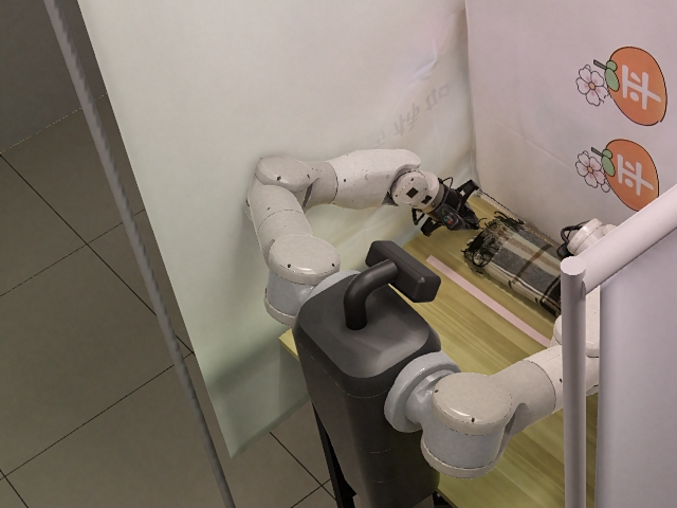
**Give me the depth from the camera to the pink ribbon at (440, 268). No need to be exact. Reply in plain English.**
I'd say 9 feet.

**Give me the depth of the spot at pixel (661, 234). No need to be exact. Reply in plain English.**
I'd say 4 feet.

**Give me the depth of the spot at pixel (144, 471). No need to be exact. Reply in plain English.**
I'd say 11 feet.

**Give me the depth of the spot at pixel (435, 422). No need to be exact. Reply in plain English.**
I'd say 6 feet.

